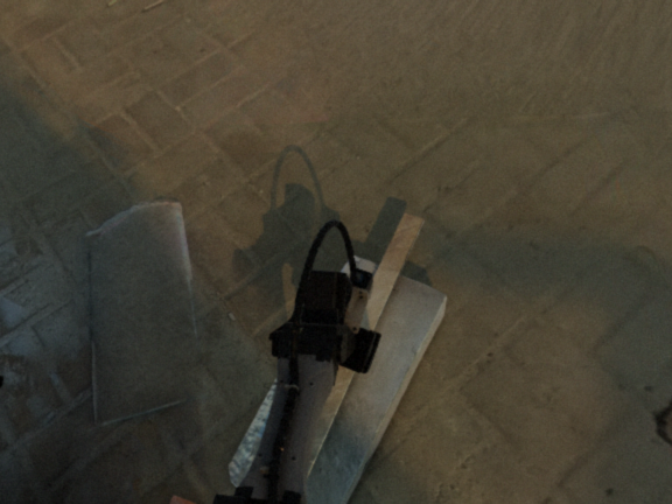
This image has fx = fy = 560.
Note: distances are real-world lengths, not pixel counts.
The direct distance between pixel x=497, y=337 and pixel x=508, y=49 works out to 0.79 metres.
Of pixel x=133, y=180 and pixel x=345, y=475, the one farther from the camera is pixel x=133, y=180.
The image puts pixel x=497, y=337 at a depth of 1.00 metres.
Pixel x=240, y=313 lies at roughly 1.09 metres from the camera.
